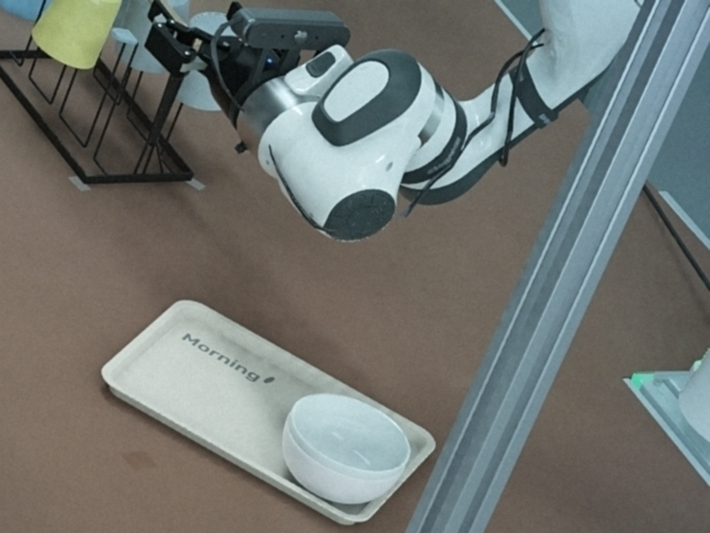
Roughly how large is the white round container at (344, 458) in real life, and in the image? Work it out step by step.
Actual span ≈ 12.0 cm
Edge pixels: (285, 421), (398, 477)
Apparent span = √((398 - 285)² + (477 - 421)²) = 126 px
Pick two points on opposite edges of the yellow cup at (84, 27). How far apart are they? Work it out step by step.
Actual span ≈ 6.9 cm
Edge pixels: (45, 11), (106, 37)
Apparent span = √((106 - 45)² + (37 - 11)²) = 66 px
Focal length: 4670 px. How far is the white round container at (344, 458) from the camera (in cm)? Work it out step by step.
Distance from the camera = focal length × actual span / apparent span = 4670 × 12.0 / 126 = 444.8 cm
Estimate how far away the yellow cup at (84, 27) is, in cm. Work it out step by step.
Distance from the camera = focal length × actual span / apparent span = 4670 × 6.9 / 66 = 488.2 cm
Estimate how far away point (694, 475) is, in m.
4.705
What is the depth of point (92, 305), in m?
4.599
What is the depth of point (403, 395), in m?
4.650
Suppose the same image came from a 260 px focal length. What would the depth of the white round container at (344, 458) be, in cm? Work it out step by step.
Distance from the camera = focal length × actual span / apparent span = 260 × 12.0 / 126 = 24.8 cm
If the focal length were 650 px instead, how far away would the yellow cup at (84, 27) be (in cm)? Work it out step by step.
Distance from the camera = focal length × actual span / apparent span = 650 × 6.9 / 66 = 68.0 cm
